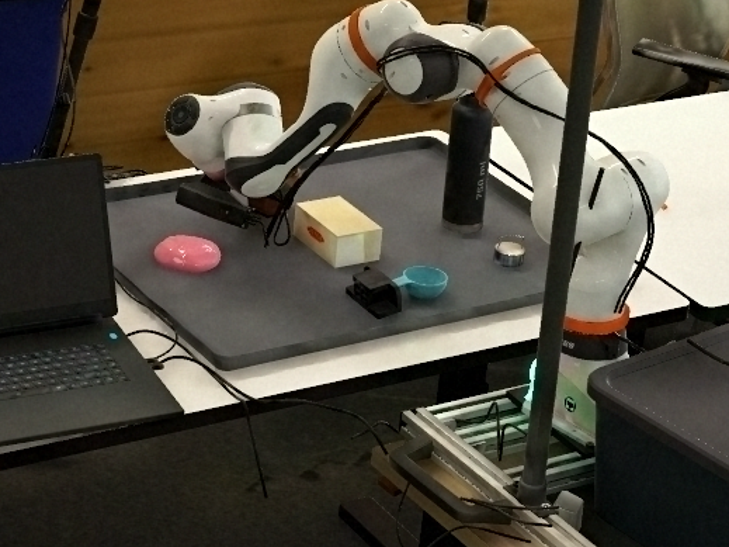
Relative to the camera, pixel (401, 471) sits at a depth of 3.46 meters.
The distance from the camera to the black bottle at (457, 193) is 4.09 meters.
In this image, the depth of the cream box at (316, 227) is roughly 3.99 meters.
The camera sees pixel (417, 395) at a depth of 5.17 meters.
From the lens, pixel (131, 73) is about 5.82 meters away.
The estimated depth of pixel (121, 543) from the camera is 4.55 meters.
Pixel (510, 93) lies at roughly 3.48 meters from the camera.
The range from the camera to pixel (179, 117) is 3.83 meters.
